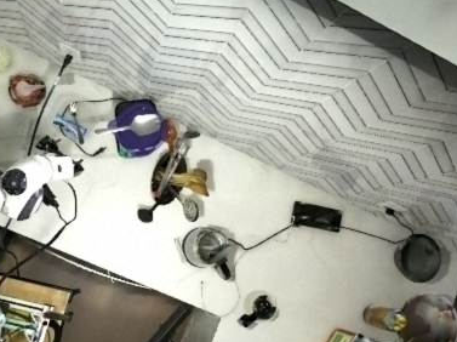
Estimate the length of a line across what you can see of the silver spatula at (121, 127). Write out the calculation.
Actual size ≈ 21.8 cm
Edges: (95, 130), (159, 123)
Apparent size = √((159 − 95)² + (130 − 123)²) = 64 px
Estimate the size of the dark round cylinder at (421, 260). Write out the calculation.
Actual size ≈ 20.4 cm
Edges: (402, 241), (436, 275)
Apparent size = √((436 − 402)² + (275 − 241)²) = 48 px
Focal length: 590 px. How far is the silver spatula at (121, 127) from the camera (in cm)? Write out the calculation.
Depth = focal length × actual size / apparent size = 590 × 21.8 / 64 = 201.0 cm
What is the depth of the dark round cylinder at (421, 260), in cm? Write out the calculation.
Depth = focal length × actual size / apparent size = 590 × 20.4 / 48 = 250.8 cm
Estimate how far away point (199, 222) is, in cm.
233.9
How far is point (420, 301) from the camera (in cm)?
251.4
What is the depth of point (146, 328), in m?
3.12
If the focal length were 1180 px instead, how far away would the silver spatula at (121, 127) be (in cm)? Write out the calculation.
Depth = focal length × actual size / apparent size = 1180 × 21.8 / 64 = 401.9 cm
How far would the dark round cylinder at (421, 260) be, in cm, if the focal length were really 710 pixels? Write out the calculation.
Depth = focal length × actual size / apparent size = 710 × 20.4 / 48 = 301.7 cm
